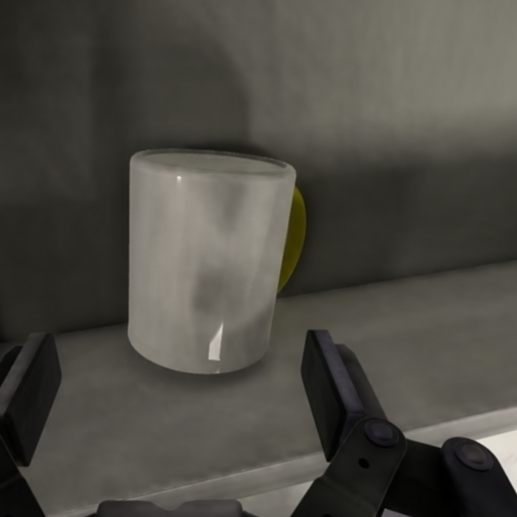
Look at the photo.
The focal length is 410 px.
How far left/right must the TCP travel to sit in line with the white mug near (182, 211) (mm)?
left 1 millimetre
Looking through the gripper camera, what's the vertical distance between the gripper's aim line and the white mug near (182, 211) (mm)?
up 30 millimetres
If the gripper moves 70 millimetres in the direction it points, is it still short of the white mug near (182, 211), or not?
no
